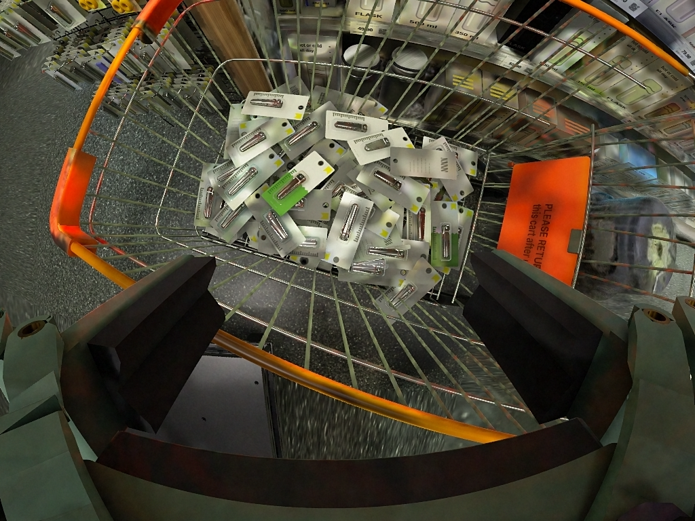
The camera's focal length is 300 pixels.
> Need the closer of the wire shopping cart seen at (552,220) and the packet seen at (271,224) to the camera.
wire shopping cart
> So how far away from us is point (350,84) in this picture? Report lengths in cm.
67.3
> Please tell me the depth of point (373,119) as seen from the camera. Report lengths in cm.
51.3
